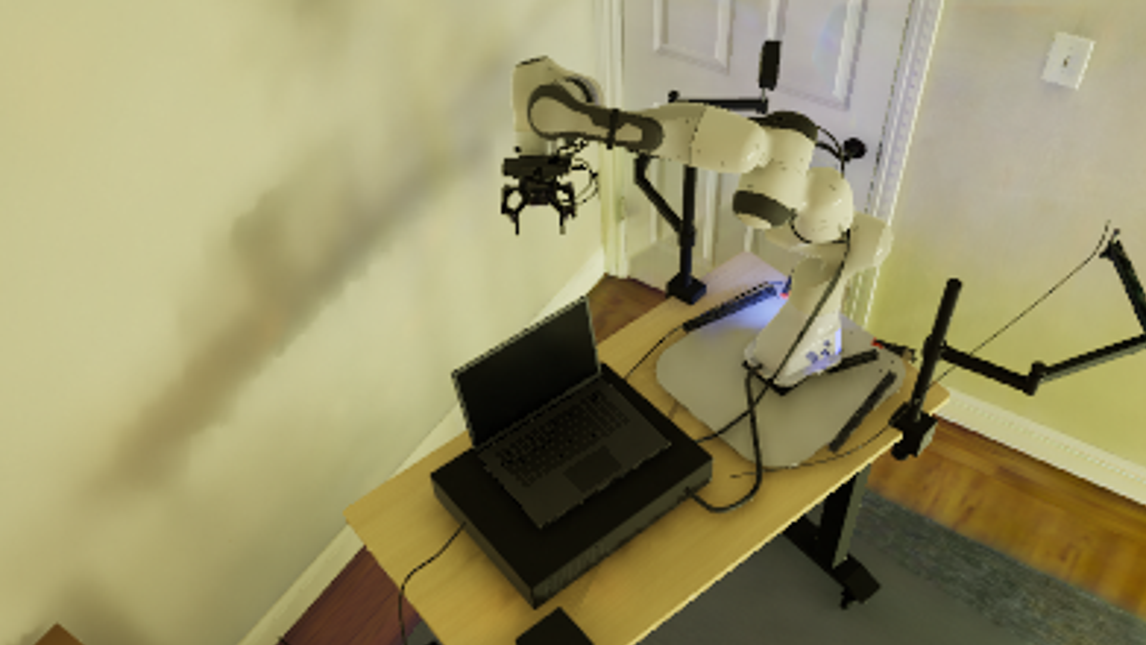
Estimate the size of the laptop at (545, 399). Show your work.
Physical size ≈ 36.2 cm
Edge pixels: (510, 338), (599, 492)
Size in the image = √((599 − 510)² + (492 − 338)²) = 178 px
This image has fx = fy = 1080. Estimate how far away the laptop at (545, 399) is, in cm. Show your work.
Distance from the camera = focal length × physical size ÷ size in the image = 1080 × 36.2 ÷ 178 = 219.6 cm
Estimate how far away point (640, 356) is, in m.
2.548
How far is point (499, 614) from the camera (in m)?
2.152
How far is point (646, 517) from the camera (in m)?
2.203
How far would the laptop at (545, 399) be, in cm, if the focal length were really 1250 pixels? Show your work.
Distance from the camera = focal length × physical size ÷ size in the image = 1250 × 36.2 ÷ 178 = 254.2 cm
